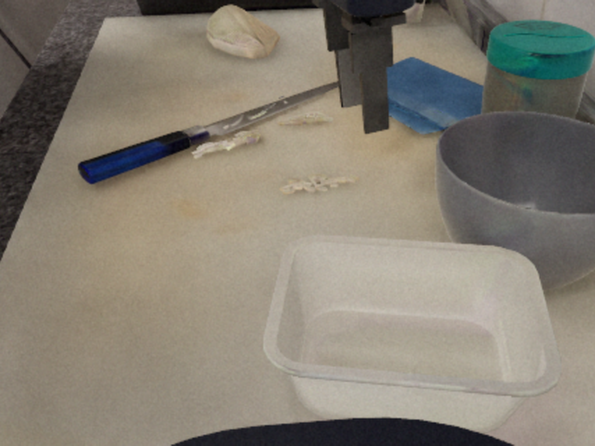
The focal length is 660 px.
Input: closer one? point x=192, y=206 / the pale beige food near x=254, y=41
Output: The nearer to the camera, of point x=192, y=206 and the pale beige food near x=254, y=41, is point x=192, y=206.
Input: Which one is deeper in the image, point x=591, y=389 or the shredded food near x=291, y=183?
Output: Given the shredded food near x=291, y=183 and point x=591, y=389, the farther one from the lens is the shredded food near x=291, y=183.
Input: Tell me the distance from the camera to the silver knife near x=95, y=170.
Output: The z-distance from the camera to the silver knife near x=95, y=170 is 58.4 centimeters.
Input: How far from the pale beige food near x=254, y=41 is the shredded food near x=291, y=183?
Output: The estimated distance from the pale beige food near x=254, y=41 to the shredded food near x=291, y=183 is 31.0 centimeters.
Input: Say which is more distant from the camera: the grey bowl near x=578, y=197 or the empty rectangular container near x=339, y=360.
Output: Comparing the grey bowl near x=578, y=197 with the empty rectangular container near x=339, y=360, the object at greater depth is the grey bowl.
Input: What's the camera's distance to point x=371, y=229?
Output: Point x=371, y=229 appears at a camera distance of 53.3 centimeters.
